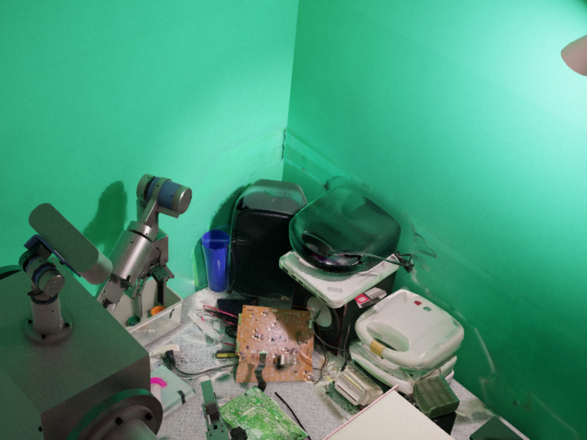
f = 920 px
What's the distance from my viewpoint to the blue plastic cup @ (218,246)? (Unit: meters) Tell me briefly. That's 2.33 m.
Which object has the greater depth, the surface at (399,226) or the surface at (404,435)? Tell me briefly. The surface at (399,226) lies farther out.
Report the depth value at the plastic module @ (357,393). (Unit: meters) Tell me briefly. Looks like 2.06 m.
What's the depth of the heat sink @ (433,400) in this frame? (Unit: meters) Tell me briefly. I'd say 1.91 m.
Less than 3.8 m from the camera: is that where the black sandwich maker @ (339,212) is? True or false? true
